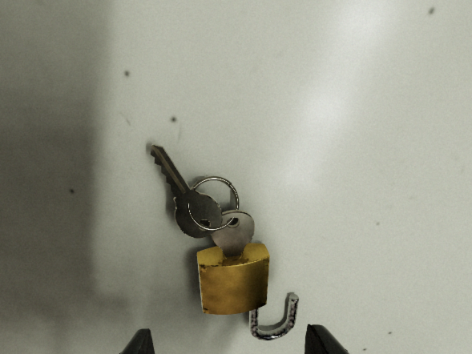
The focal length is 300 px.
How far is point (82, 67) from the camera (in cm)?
7.9
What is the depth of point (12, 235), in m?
0.107
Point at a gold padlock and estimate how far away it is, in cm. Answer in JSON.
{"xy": [219, 274], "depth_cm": 9.9}
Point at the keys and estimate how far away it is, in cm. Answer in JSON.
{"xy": [187, 208], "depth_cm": 9.1}
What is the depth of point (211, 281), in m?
0.101
